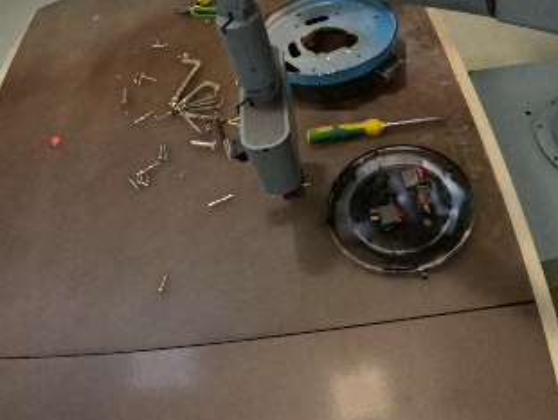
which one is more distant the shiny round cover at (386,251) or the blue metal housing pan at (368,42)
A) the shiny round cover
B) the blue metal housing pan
B)
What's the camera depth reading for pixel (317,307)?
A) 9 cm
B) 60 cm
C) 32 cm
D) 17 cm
B)
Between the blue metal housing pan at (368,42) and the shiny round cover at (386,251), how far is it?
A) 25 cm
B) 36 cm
B)
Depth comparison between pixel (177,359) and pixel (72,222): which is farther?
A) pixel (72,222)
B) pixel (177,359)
A)
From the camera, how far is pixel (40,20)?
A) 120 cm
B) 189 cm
A)
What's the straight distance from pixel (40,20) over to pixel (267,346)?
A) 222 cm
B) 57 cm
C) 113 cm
C)
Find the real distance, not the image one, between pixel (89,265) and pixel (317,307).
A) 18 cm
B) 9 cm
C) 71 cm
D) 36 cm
D)
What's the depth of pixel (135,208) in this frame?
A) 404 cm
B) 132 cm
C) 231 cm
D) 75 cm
D)
